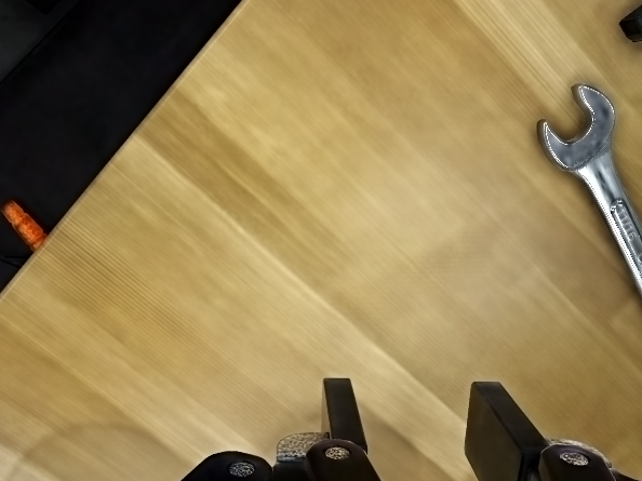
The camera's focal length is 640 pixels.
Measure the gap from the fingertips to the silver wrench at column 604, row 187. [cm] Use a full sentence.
The straight-line distance between the gripper tips and the silver wrench at column 604, row 187 is 19.7 cm.
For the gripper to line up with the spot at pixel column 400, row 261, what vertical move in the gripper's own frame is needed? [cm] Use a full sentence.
In the gripper's frame, the spot at pixel column 400, row 261 sits relative to its pointing line, up or down, at 0.6 cm up.
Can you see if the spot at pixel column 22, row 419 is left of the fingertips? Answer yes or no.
yes
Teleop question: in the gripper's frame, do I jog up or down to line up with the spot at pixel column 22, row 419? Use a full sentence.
To aim directly at the spot at pixel column 22, row 419, the end effector must shift, in its own frame, down.
